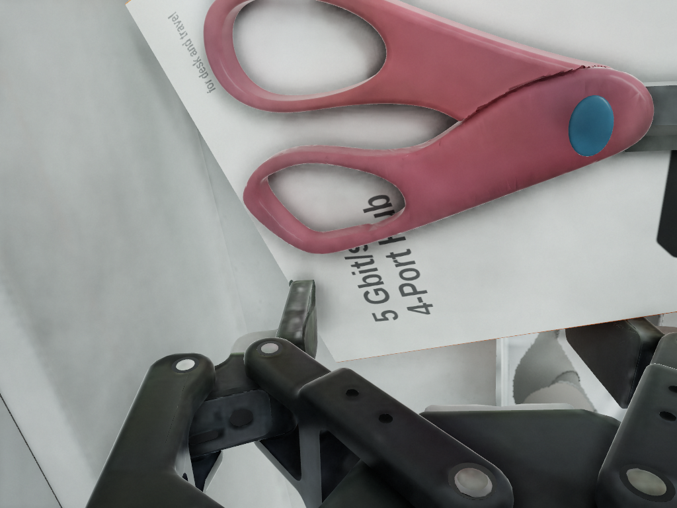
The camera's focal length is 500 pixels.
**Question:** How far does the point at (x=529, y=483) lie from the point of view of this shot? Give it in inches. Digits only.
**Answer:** 3.2

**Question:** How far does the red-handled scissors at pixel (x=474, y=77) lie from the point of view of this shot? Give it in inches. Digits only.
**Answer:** 4.1

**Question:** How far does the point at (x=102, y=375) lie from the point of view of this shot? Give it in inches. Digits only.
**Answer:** 5.1

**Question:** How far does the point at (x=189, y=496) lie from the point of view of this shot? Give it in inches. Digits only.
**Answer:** 3.0

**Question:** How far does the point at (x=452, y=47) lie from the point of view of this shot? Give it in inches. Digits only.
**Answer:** 4.0

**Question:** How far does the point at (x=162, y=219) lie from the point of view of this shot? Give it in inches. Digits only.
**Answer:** 6.4

